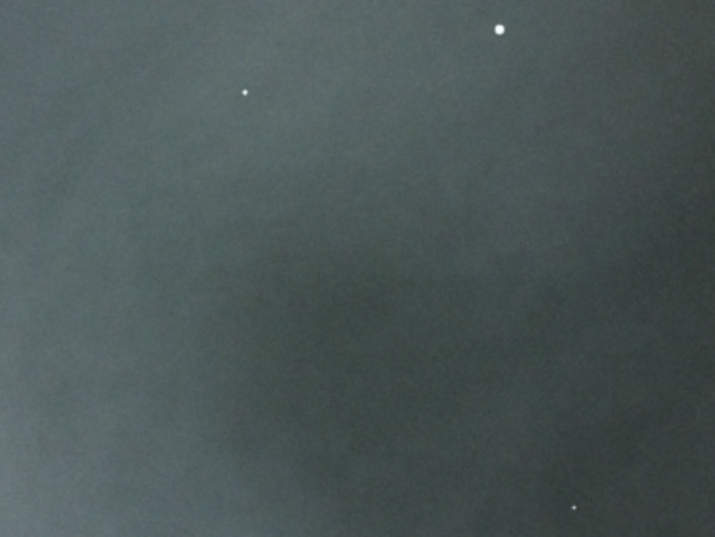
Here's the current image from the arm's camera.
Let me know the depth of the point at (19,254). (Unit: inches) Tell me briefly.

The depth of the point at (19,254) is 6.3 in.

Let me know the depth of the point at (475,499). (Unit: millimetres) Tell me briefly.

In this image, the depth of the point at (475,499) is roughly 167 mm.

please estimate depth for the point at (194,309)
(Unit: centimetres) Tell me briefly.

Measured from the camera, the point at (194,309) is 16.2 cm away.

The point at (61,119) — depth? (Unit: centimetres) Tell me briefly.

The point at (61,119) has a depth from the camera of 15.8 cm.

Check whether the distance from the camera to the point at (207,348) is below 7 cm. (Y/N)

N

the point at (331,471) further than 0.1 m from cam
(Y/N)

Y

